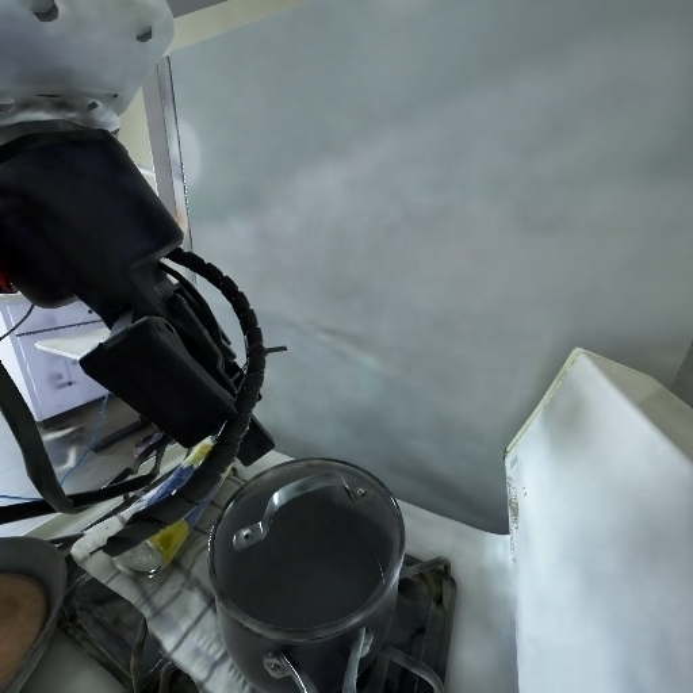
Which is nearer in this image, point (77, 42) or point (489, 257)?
point (77, 42)

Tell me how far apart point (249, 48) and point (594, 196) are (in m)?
0.45

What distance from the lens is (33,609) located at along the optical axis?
0.28 metres

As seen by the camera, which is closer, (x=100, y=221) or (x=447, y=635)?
(x=100, y=221)

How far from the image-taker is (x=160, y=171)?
0.51 metres

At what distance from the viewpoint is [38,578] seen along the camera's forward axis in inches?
11.99

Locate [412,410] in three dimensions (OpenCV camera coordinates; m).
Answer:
(0.094, 0.092, 0.422)

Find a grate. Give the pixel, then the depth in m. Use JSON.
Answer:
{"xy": [77, 635], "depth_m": 0.272}

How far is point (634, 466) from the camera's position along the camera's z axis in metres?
0.15

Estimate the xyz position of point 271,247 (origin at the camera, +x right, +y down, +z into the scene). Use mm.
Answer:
(-115, -153, 451)

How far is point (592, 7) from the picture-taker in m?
0.25

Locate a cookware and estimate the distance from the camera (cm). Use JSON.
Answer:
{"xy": [340, 559], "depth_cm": 22.0}

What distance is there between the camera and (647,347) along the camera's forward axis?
0.29 metres

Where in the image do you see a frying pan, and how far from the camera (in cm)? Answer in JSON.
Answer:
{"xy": [37, 563], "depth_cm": 31.0}

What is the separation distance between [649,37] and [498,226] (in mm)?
166

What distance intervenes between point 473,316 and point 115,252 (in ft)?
1.11

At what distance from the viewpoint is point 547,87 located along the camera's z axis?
0.890ft

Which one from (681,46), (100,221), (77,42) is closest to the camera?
(77,42)

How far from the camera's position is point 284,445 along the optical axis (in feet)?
1.84

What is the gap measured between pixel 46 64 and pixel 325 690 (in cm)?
35.3
